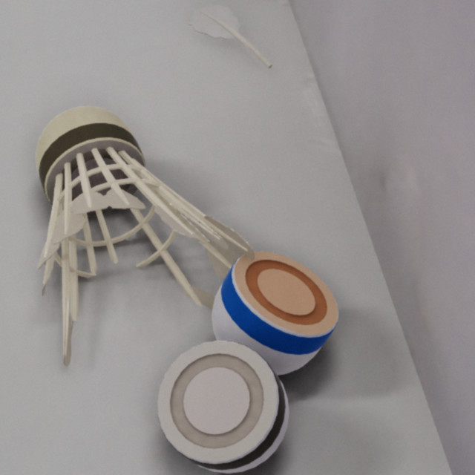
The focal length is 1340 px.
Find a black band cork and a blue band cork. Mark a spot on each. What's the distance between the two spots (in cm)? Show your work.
Black band cork: at (207, 397), depth ≈ 28.1 cm
Blue band cork: at (304, 315), depth ≈ 29.7 cm
Offset across the image ≈ 2.8 cm
Depth offset = 29.7 − 28.1 = 1.6 cm
Straight-line distance = √(offset across the image² + depth offset²) = √(2.8² + 1.6²) = 3.2 cm
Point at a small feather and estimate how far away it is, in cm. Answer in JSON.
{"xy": [202, 22], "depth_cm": 40.2}
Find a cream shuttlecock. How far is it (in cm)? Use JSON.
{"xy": [100, 168], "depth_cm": 32.1}
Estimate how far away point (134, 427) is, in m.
0.30
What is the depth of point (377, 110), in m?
0.33
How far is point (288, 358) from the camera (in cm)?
29.6
